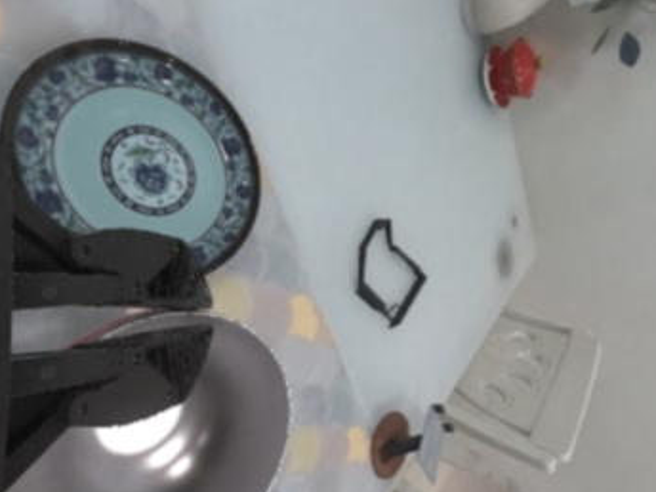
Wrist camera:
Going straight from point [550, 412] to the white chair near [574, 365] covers 143 millimeters.
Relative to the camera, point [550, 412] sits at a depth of 666 millimeters.
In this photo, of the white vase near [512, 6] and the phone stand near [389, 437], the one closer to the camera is the phone stand.
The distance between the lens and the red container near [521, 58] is 702 millimeters.
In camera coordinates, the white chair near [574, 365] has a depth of 748 millimeters.
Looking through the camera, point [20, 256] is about 99 millimeters away.
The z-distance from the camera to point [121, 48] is 293 millimeters.
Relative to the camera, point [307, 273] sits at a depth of 437 millimeters.
